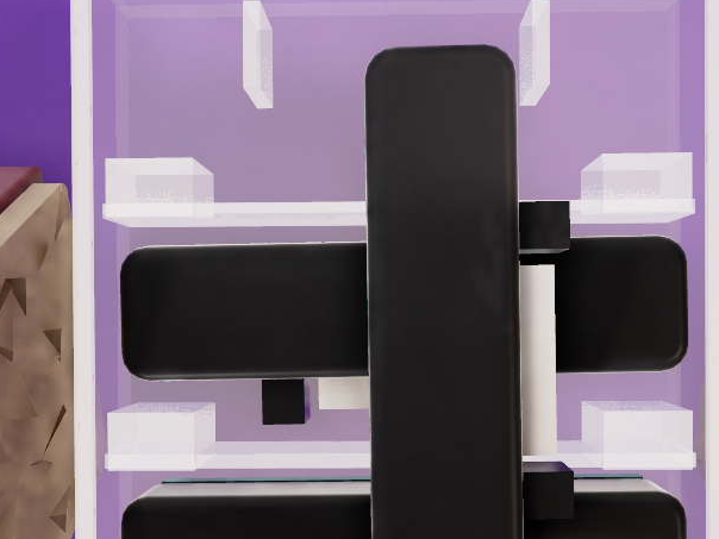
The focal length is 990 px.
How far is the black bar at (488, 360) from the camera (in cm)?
6.4
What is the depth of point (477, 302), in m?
0.061
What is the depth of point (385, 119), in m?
0.061
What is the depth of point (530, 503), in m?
0.062
